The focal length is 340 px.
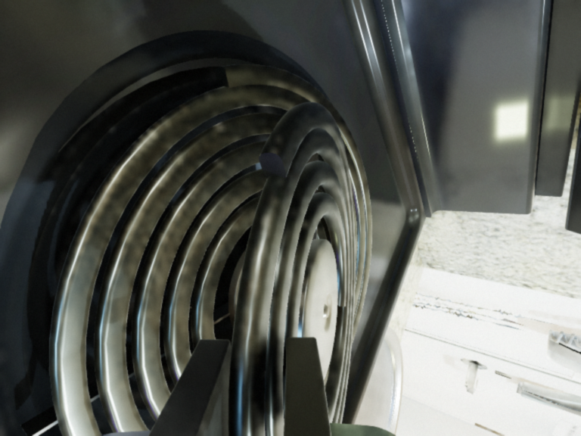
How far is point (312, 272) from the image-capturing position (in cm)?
11.4

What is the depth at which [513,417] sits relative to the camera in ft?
3.921

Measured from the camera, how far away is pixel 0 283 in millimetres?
88

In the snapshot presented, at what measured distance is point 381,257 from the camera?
294 mm

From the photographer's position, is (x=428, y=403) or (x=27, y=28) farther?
(x=428, y=403)

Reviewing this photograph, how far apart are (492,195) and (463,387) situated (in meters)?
1.141

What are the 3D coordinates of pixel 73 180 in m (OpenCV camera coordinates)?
(-0.067, -0.012, 0.106)

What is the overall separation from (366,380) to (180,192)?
8.30 inches

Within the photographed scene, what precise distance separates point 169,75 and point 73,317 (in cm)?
8.4

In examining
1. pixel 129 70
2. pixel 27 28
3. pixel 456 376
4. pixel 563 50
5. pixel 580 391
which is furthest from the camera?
pixel 456 376

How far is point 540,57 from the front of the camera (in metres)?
0.205

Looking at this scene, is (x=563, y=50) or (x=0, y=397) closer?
(x=0, y=397)

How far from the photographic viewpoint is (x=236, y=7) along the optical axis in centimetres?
13.7

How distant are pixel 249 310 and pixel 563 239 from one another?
49.1 centimetres

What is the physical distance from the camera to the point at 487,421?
1416 mm

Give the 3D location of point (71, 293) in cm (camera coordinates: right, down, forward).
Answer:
(-5.7, 2.0, 8.9)

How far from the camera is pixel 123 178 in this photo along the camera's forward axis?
0.096 meters
